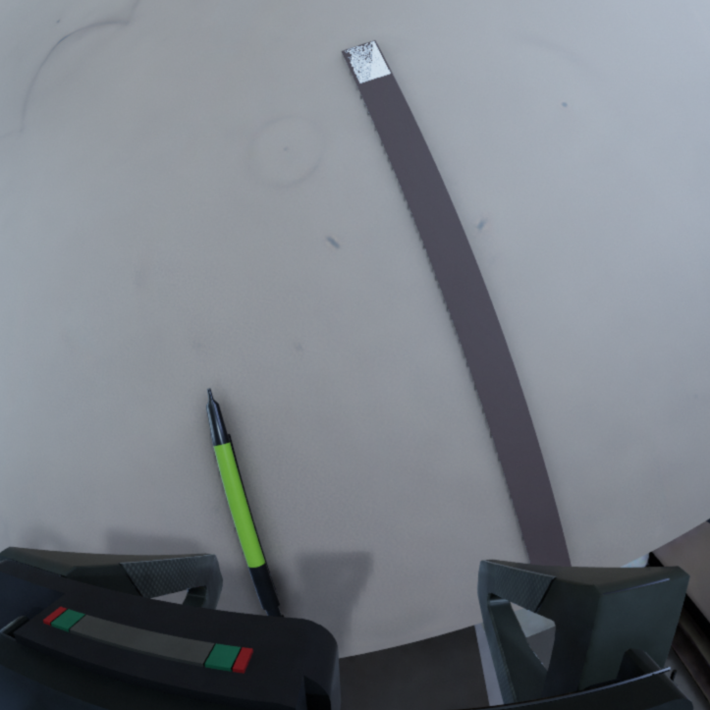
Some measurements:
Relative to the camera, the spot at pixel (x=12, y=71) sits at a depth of 26.4 centimetres.
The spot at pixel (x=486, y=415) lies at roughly 20.6 centimetres from the camera.
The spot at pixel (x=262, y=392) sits 22.4 centimetres from the camera.
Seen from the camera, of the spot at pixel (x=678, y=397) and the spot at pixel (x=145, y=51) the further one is the spot at pixel (x=145, y=51).
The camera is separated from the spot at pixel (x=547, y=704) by 3.6 centimetres.
